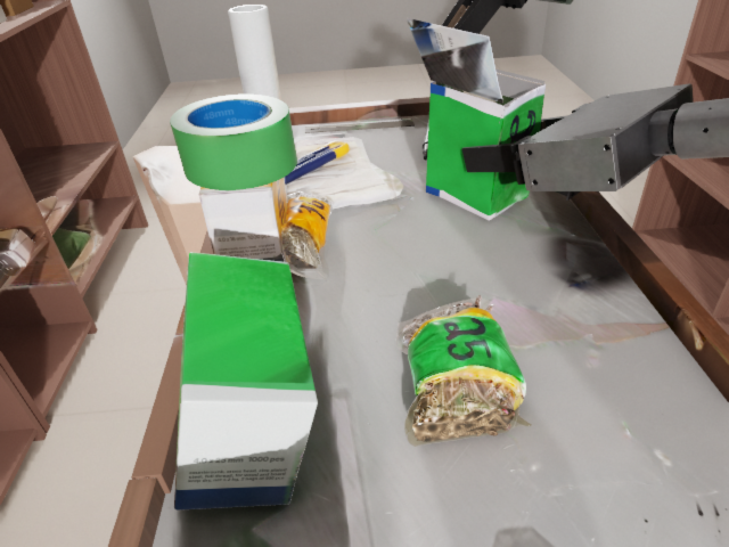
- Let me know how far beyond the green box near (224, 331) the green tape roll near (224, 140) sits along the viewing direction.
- 13.5cm.
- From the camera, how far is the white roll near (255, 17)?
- 65.6cm.
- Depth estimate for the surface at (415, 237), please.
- 56.5cm.
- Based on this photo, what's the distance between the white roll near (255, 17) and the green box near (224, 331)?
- 49.3cm.
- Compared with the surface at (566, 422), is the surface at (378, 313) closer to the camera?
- No.
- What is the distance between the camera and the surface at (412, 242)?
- 55.8cm.
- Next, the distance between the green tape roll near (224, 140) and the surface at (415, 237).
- 22.0cm.
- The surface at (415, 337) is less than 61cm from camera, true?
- Yes.
